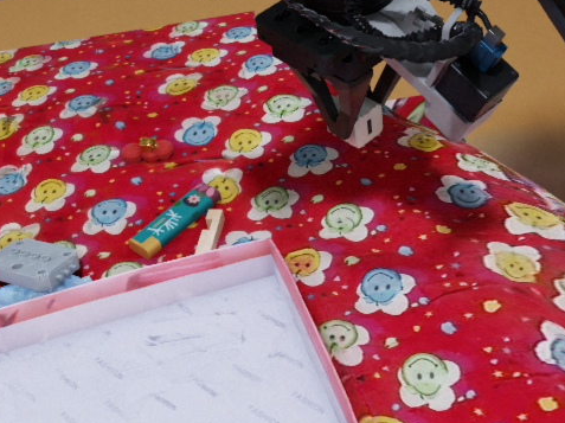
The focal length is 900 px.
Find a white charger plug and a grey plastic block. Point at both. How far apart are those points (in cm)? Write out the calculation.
White charger plug: at (371, 125), depth ≈ 60.0 cm
Grey plastic block: at (46, 262), depth ≈ 63.0 cm
Difference across the image ≈ 24.2 cm
Depth difference = 63.0 - 60.0 = 3.0 cm
Straight-line distance = √(difference across the image² + depth difference²) = √(24.2² + 3.0²) = 24.4 cm
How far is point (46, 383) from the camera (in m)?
0.572
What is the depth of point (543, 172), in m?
1.308
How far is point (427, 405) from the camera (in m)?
0.521
